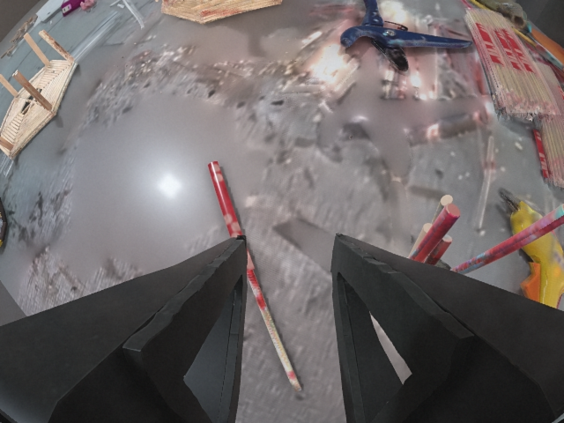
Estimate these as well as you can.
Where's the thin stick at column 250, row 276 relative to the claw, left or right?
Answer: The answer is left.
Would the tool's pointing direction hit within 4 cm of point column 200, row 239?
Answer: no
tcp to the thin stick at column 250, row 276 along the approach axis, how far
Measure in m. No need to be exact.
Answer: Estimated 0.06 m.
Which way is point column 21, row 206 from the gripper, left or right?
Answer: The answer is left.
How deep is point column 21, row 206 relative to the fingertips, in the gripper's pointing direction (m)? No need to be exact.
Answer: Still 0.11 m.
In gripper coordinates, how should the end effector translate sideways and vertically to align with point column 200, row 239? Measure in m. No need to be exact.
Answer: Shift 0.06 m to the left and 0.05 m down.
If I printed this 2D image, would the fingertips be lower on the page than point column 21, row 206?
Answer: Yes.
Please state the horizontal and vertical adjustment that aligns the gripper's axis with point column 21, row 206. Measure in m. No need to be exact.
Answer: To center point column 21, row 206 on the tool axis, the gripper moves 0.31 m to the left and 0.03 m down.
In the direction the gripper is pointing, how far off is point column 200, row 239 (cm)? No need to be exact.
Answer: Something like 8 cm.
